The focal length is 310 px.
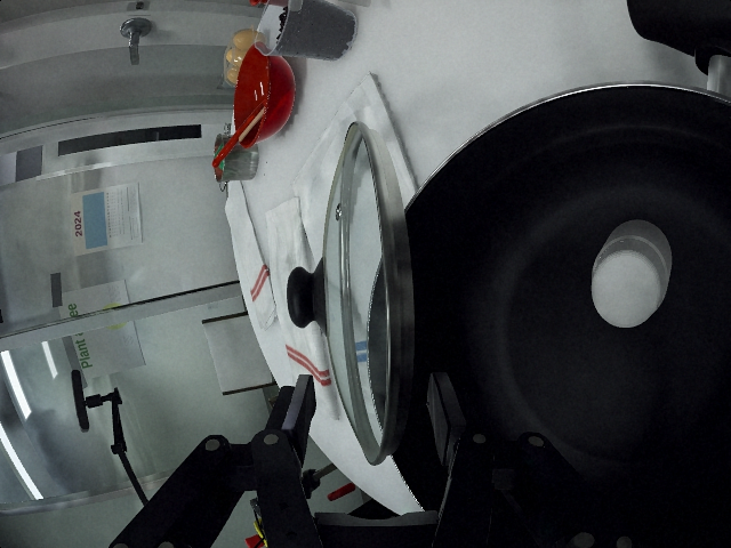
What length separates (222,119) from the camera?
134.7 centimetres

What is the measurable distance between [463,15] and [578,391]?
0.284 m

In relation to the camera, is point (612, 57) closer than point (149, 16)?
Yes

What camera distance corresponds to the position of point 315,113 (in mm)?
354

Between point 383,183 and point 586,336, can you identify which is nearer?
point 383,183

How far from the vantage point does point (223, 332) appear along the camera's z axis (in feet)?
4.760

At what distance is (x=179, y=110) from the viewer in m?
1.131

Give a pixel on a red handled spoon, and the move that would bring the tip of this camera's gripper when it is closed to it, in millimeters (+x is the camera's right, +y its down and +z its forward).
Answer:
(256, 112), offset (-169, -296, 280)

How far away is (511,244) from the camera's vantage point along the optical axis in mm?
187

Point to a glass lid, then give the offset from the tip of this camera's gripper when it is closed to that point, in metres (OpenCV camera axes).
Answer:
(372, 215), offset (0.000, -0.073, -0.010)

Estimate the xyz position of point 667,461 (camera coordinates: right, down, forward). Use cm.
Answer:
(19.5, 12.1, 10.8)

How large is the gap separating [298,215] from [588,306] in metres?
0.358

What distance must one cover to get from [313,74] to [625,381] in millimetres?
442

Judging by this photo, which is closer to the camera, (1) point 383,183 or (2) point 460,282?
(1) point 383,183

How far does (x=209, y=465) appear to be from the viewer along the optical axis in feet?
0.241

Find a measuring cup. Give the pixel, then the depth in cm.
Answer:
[322, 45], 25.8 cm

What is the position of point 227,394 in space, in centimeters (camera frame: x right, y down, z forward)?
(-72.9, 63.8, 147.3)

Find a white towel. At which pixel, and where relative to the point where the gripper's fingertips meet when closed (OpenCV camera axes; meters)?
(260, 290), offset (-0.213, -0.016, 0.471)

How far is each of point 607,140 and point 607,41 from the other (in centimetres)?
7.9

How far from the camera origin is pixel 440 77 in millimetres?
210

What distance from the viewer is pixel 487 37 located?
16.8 cm

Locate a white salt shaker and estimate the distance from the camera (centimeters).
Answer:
(635,231), 9.9 centimeters
